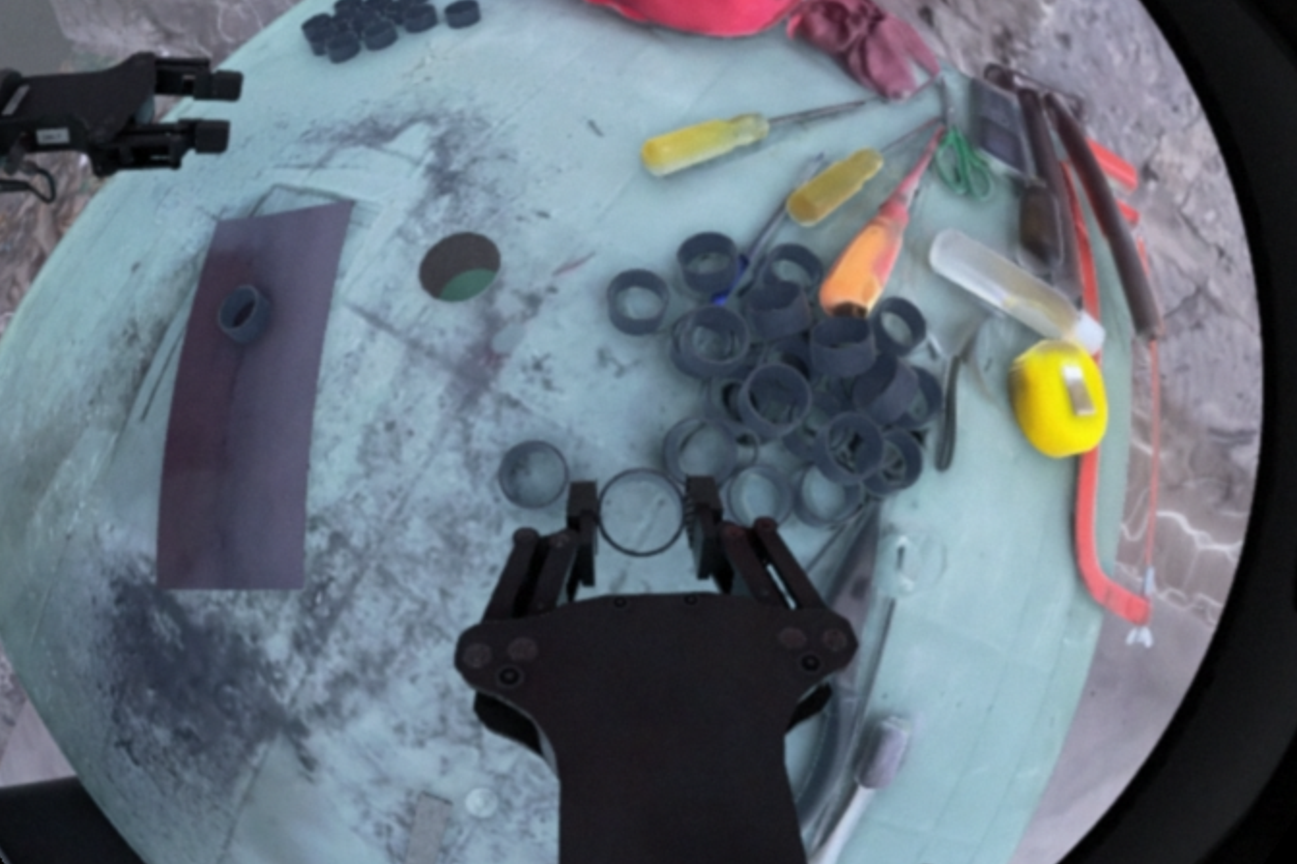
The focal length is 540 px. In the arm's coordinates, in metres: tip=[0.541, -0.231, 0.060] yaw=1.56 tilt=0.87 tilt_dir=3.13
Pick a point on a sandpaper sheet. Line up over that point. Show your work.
Sandpaper sheet: at (232, 499)
Spot straight below the gripper: (633, 517)
Error right in the image ≈ -0.204 m
Error up in the image ≈ 0.004 m
Image right, in the arm's axes = (cos(yaw), sin(yaw)) = (cos(1.56), sin(1.56)) = (0.011, 1.000)
Image up, in the arm's axes = (-sin(yaw), cos(yaw)) = (-1.000, 0.011)
Move = error right × image right + error up × image up = -0.204 × (0.011, 1.000) + 0.004 × (-1.000, 0.011) = (-0.006, -0.204) m
Goal = tip + move = (0.541, -0.231) + (-0.006, -0.204) = (0.535, -0.435) m
Length of the move = √((-0.006)² + (-0.204)²) = 0.204 m
Already lined up (within 0.02 m)? 0.204 ≥ 0.02, so no
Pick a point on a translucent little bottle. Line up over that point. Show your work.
Translucent little bottle: at (1029, 296)
Spot straight below the gripper: (633, 517)
Error right in the image ≈ 0.235 m
Error up in the image ≈ 0.104 m
Image right, in the arm's axes = (cos(yaw), sin(yaw)) = (cos(1.56), sin(1.56)) = (0.011, 1.000)
Image up, in the arm's axes = (-sin(yaw), cos(yaw)) = (-1.000, 0.011)
Move = error right × image right + error up × image up = 0.235 × (0.011, 1.000) + 0.104 × (-1.000, 0.011) = (-0.101, 0.236) m
Goal = tip + move = (0.541, -0.231) + (-0.101, 0.236) = (0.440, 0.005) m
Length of the move = √((-0.101)² + 0.236²) = 0.257 m
Already lined up (within 0.02 m)? 0.257 ≥ 0.02, so no
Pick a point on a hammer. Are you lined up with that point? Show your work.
Hammer: at (1040, 134)
Spot straight below the gripper: (633, 517)
Error right in the image ≈ 0.339 m
Error up in the image ≈ 0.266 m
Image right, in the arm's axes = (cos(yaw), sin(yaw)) = (cos(1.56), sin(1.56)) = (0.011, 1.000)
Image up, in the arm's axes = (-sin(yaw), cos(yaw)) = (-1.000, 0.011)
Move = error right × image right + error up × image up = 0.339 × (0.011, 1.000) + 0.266 × (-1.000, 0.011) = (-0.262, 0.342) m
Goal = tip + move = (0.541, -0.231) + (-0.262, 0.342) = (0.279, 0.111) m
Length of the move = √((-0.262)² + 0.342²) = 0.431 m
Lined up (within 0.02 m)? 0.431 ≥ 0.02, so no
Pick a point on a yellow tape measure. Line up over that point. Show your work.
Yellow tape measure: at (1056, 399)
Spot straight below the gripper: (633, 517)
Error right in the image ≈ 0.224 m
Error up in the image ≈ 0.037 m
Image right, in the arm's axes = (cos(yaw), sin(yaw)) = (cos(1.56), sin(1.56)) = (0.011, 1.000)
Image up, in the arm's axes = (-sin(yaw), cos(yaw)) = (-1.000, 0.011)
Move = error right × image right + error up × image up = 0.224 × (0.011, 1.000) + 0.037 × (-1.000, 0.011) = (-0.035, 0.224) m
Goal = tip + move = (0.541, -0.231) + (-0.035, 0.224) = (0.506, -0.007) m
Length of the move = √((-0.035)² + 0.224²) = 0.227 m
Already lined up (within 0.02 m)? 0.227 ≥ 0.02, so no
